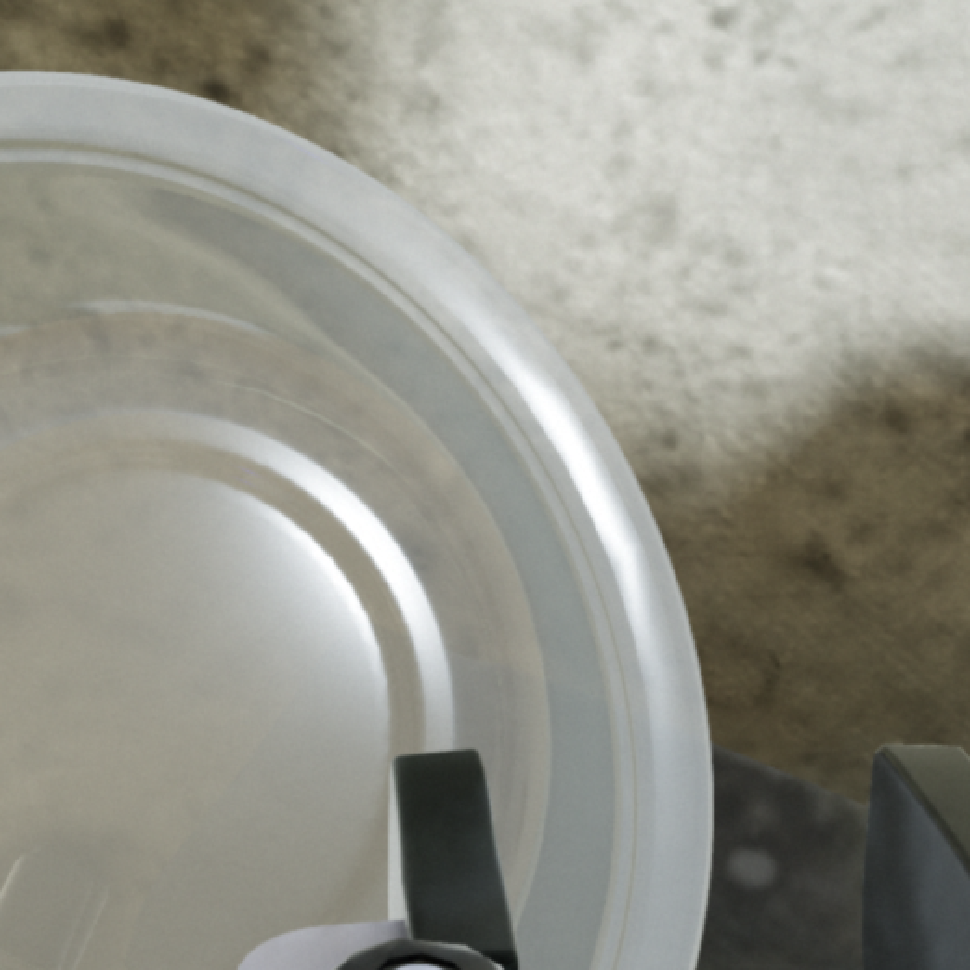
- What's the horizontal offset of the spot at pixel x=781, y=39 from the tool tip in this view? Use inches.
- right by 1.1in
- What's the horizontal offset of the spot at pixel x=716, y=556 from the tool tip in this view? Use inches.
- right by 1.0in
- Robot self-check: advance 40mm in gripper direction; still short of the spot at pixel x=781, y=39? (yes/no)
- yes
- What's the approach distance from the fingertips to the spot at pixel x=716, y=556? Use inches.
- ~4.0in
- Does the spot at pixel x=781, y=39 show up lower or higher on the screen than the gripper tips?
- higher
